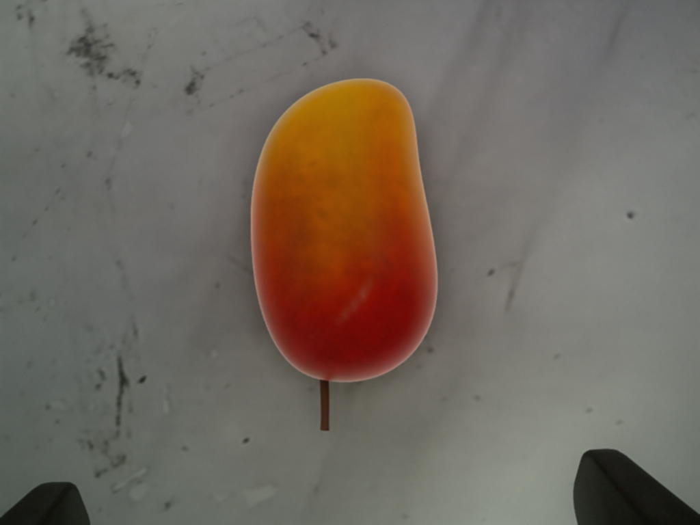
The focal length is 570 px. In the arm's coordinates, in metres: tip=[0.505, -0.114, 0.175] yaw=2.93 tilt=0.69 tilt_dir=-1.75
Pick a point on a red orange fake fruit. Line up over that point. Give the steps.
Red orange fake fruit: at (355, 306)
Going straight down, the gripper lands at: (342, 426)
Error right in the picture ~ 0.006 m
Error up in the picture ~ 0.033 m
Picture right, in the arm's axes = (cos(yaw), sin(yaw)) = (cos(2.93), sin(2.93)) = (-0.978, 0.210)
Picture up, in the arm's axes = (-sin(yaw), cos(yaw)) = (-0.210, -0.978)
Move = error right * picture right + error up * picture up = 0.006 * (-0.978, 0.210) + 0.033 * (-0.210, -0.978) = (-0.013, -0.031) m
Goal = tip + move = (0.505, -0.114) + (-0.013, -0.031) = (0.492, -0.145) m
Length of the move = sqrt((-0.013)**2 + (-0.031)**2) = 0.034 m
Lined up to begin with (within 0.02 m)? 0.034 >= 0.02, so no
